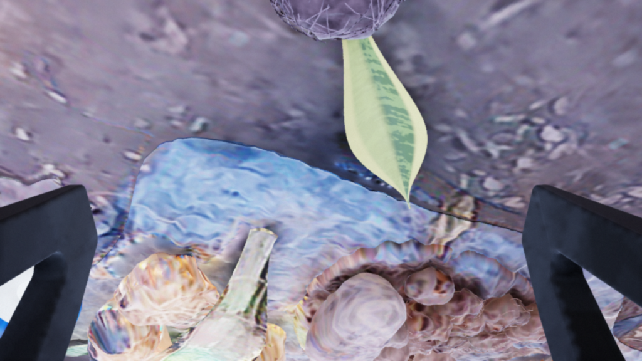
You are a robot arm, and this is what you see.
Of the point at x=371, y=164 and the point at x=54, y=347, which lies nearer to the camera?

the point at x=54, y=347

What's the camera's distance to the point at x=388, y=253?

around 36.1 cm

Find the distance between the point at x=152, y=285 and the camera.

around 34.5 cm

the depth at the point at x=69, y=285?

around 10.7 cm

